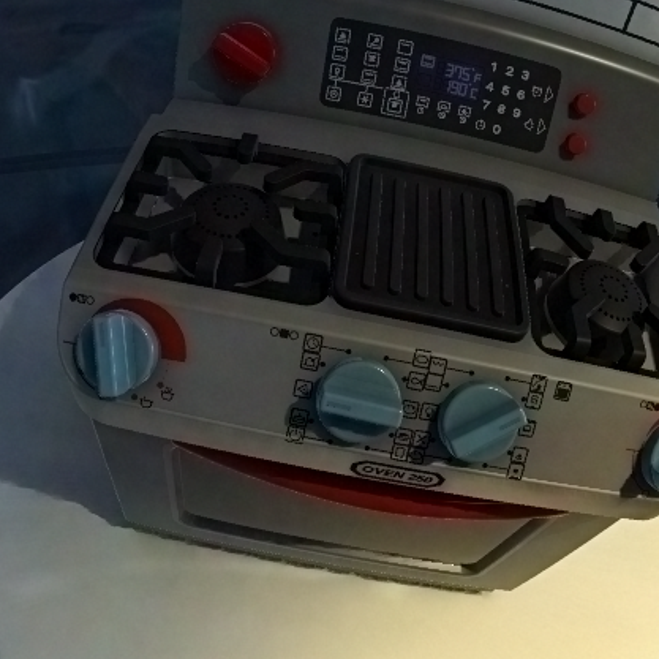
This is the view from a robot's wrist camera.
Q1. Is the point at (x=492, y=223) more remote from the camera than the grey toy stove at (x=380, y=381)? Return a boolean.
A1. true

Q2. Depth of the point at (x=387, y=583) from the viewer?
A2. approx. 59.0 cm

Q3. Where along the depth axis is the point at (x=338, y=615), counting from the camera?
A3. approx. 56.3 cm

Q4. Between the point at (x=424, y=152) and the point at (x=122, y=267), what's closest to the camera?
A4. the point at (x=122, y=267)

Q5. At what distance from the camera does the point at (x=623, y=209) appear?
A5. approx. 40.4 cm

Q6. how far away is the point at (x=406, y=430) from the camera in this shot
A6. approx. 30.5 cm

